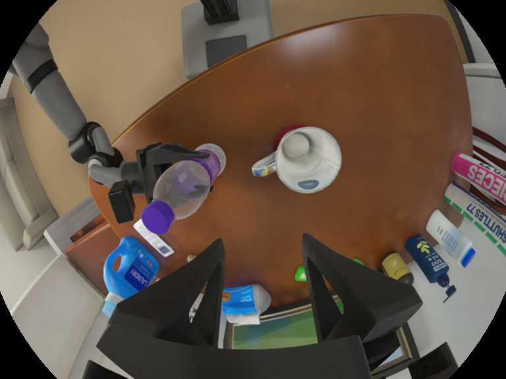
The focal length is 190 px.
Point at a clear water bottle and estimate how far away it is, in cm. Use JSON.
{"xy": [180, 178], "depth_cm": 18.7}
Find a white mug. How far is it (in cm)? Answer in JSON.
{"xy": [310, 152], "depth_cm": 33.3}
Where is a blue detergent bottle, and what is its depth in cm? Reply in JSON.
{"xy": [134, 275], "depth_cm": 39.8}
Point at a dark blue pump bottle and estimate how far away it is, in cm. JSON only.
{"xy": [429, 266], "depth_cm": 31.3}
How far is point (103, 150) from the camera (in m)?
0.24
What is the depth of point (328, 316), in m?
0.07
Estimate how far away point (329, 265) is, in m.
0.07
